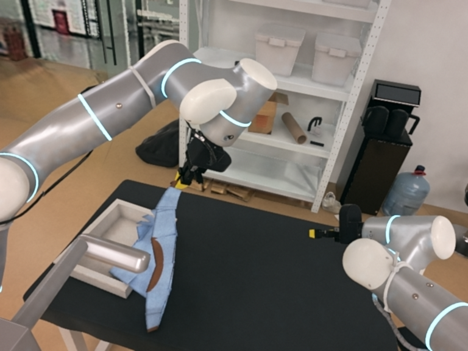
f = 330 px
object width the bin at pixel (339, 61) - 0.25 metres
farther from viewpoint the tube vs the bin at pixel (339, 61) - the tube
